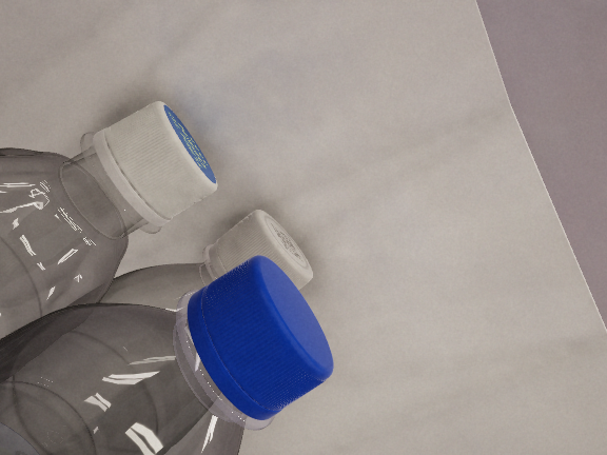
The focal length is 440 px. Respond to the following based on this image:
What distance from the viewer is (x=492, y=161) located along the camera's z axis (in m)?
0.147

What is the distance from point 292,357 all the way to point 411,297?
89mm

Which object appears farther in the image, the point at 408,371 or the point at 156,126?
the point at 408,371

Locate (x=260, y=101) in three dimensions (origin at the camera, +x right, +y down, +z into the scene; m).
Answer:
(-0.013, -0.039, 0.138)

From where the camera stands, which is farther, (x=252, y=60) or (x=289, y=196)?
(x=289, y=196)

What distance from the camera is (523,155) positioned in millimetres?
143

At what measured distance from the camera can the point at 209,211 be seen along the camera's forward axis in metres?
0.169

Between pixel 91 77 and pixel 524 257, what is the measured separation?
14.4cm

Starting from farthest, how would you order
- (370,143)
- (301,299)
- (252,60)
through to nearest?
(370,143) > (252,60) > (301,299)

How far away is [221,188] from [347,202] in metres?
0.046

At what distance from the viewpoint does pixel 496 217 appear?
148 mm

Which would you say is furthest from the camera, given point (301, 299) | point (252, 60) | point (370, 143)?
point (370, 143)

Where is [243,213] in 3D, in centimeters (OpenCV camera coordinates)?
(-2.2, -0.5, 17.0)

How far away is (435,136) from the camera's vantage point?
0.491 feet

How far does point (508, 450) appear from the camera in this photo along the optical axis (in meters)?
0.137

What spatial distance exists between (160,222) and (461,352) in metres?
0.111

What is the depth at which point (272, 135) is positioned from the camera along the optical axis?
14.7 cm

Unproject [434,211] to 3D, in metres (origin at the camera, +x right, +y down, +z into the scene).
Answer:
(0.047, -0.006, 0.154)

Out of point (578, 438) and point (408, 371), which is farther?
point (408, 371)

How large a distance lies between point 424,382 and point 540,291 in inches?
2.07

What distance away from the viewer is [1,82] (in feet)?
0.385

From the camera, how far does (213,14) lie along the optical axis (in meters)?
0.119

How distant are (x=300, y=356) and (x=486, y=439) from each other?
0.097 meters
